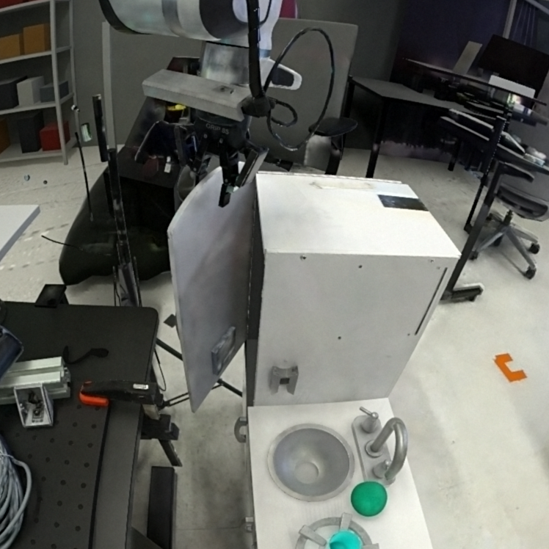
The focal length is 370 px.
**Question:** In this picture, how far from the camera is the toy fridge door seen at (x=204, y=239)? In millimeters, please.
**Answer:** 576 mm.

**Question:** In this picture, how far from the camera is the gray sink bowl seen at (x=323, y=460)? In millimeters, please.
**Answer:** 685 mm.

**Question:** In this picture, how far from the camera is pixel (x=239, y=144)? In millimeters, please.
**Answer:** 462 mm.

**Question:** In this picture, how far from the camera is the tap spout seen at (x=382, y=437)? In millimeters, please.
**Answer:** 592 mm.

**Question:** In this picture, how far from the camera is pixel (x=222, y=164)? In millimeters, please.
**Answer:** 480 mm.

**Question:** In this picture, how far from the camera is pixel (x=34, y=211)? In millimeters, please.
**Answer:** 871 mm.

